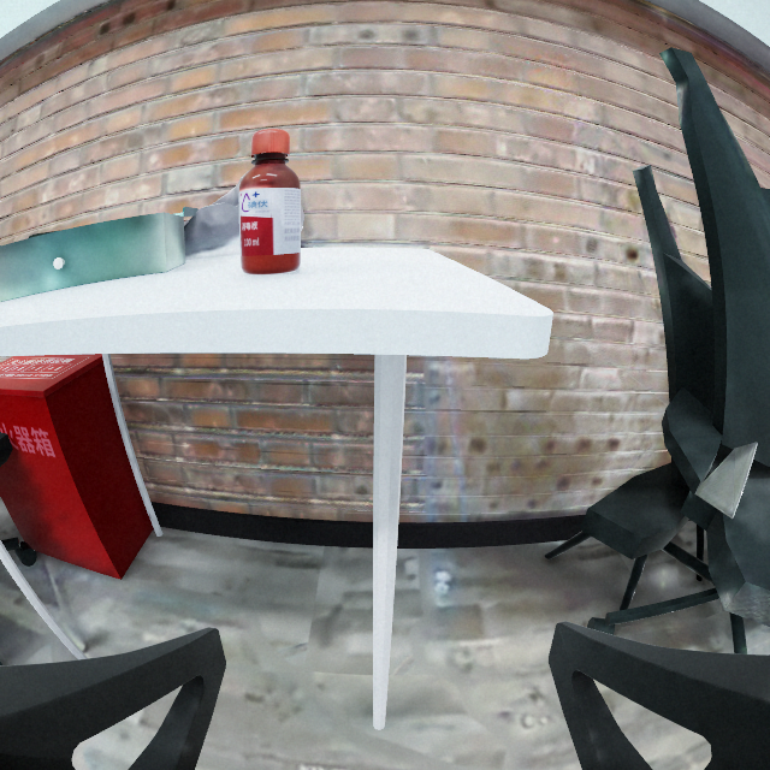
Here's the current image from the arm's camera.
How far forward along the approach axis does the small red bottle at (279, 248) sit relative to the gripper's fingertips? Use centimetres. 18.2
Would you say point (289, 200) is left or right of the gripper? left
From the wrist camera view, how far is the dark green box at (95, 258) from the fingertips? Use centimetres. 42.0
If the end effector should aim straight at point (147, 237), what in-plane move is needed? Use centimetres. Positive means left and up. (23.7, 20.9)
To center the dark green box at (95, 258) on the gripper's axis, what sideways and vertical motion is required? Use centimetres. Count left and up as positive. (29.4, 19.2)
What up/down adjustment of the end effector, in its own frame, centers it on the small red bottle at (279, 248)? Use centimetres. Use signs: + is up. 16.1
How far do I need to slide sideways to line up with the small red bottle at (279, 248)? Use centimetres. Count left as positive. 7.5
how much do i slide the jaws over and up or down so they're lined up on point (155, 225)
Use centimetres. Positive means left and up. (22.7, 22.0)
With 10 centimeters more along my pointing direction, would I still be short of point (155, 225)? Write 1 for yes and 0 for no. 1
